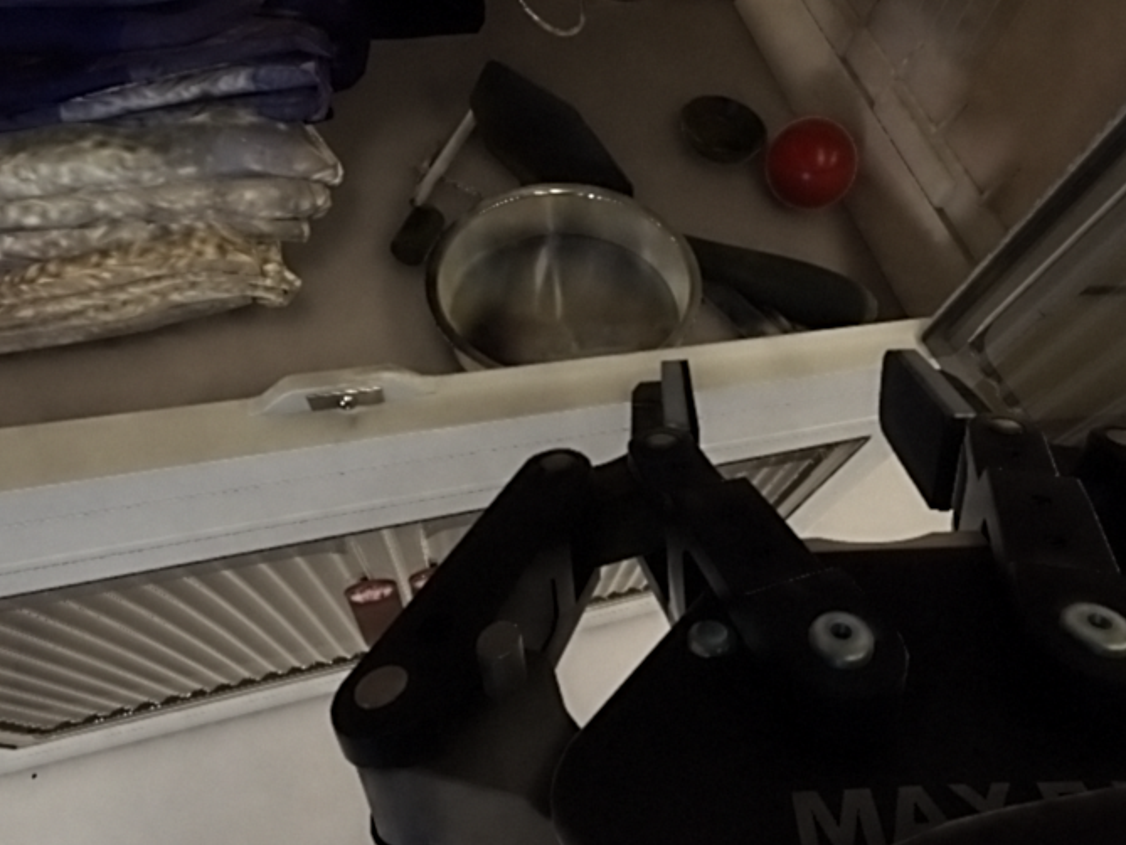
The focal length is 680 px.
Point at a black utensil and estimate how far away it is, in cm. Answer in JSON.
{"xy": [551, 145], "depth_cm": 27.2}
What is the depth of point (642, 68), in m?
0.345
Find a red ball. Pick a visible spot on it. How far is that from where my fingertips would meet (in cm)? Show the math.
Where the fingertips would meet: at (783, 391), depth ~ 16.8 cm
Red ball: at (810, 152), depth ~ 28.2 cm
Ahead = object depth - fingertip depth = 28.2 - 16.8 = 11.4 cm
Right of the fingertips ~ 3.4 cm
Down from the fingertips ~ -10.1 cm
Straight-line distance = sqrt(ahead**2 + right**2 + down**2) = sqrt(11.4**2 + 3.4**2 + (-10.1)**2) = 15.6 cm
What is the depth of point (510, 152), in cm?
27.9
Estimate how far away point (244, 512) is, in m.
0.191
